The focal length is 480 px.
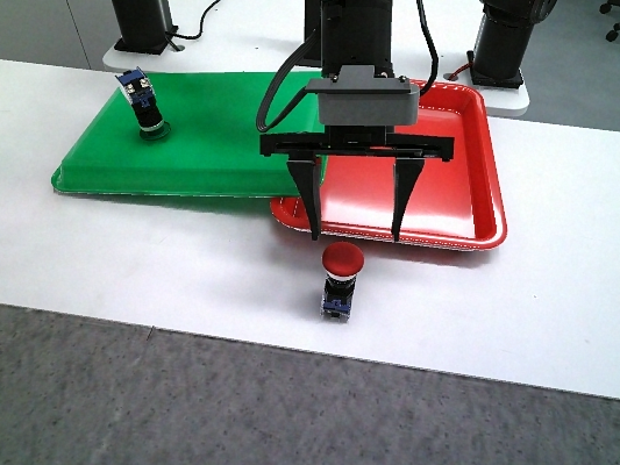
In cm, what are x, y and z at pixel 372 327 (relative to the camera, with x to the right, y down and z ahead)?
(6.0, 9.1, 45.7)

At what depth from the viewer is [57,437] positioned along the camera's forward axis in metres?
0.291

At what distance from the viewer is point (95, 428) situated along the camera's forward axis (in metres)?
0.295

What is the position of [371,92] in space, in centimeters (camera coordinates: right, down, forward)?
(3.8, -8.7, 29.8)

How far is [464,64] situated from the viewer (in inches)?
31.67

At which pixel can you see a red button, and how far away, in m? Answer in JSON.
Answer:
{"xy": [340, 300], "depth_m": 0.438}

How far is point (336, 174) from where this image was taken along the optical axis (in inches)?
23.49

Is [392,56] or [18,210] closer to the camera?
[18,210]

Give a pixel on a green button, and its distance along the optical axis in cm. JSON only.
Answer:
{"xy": [139, 94], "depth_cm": 52.5}

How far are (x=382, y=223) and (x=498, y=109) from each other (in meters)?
0.326

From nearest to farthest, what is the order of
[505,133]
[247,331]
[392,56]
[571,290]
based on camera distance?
[247,331] → [571,290] → [505,133] → [392,56]

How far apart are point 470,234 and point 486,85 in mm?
333

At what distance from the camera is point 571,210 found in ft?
1.869

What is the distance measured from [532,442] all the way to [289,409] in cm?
15.2

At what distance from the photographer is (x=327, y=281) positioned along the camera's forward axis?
1.460 feet

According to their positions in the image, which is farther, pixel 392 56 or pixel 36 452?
pixel 392 56

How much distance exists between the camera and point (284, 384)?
0.316 metres

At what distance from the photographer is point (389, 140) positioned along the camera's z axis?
1.216 feet

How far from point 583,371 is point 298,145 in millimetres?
327
